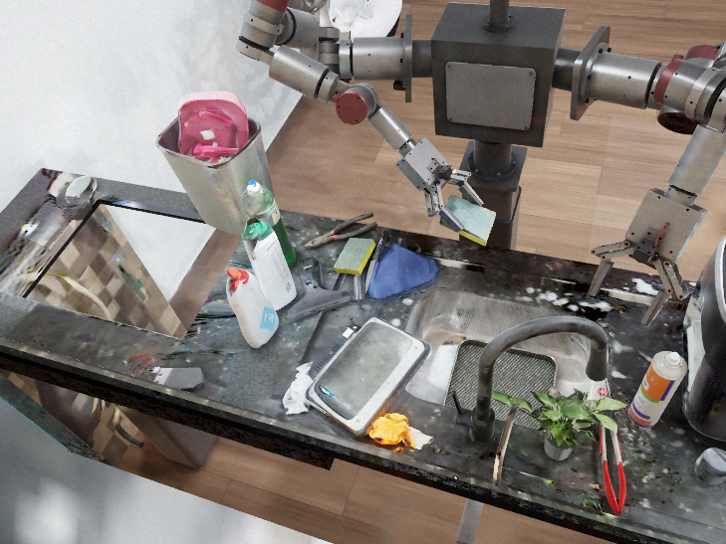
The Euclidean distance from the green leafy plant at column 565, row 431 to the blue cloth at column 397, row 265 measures 57 cm.
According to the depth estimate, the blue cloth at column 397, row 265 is 155 cm from the camera.
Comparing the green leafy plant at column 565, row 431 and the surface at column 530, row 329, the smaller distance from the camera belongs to the surface at column 530, row 329.
